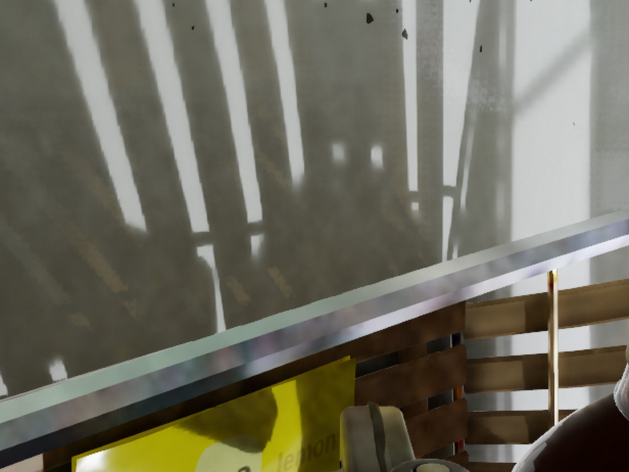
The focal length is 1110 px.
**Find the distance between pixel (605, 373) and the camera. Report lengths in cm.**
Measured from the camera, pixel (605, 373) is 24.4 centimeters away.

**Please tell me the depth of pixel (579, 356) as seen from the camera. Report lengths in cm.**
The depth of pixel (579, 356) is 24.5 centimeters.

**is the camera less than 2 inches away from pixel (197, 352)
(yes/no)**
No.

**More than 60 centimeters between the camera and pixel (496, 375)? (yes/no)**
No.

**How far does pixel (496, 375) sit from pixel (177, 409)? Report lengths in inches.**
Pixel (496, 375) lies at a distance from pixel (177, 409) of about 3.4 inches.

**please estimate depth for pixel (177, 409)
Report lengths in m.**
The distance between the lens and pixel (177, 409) is 0.196 meters.

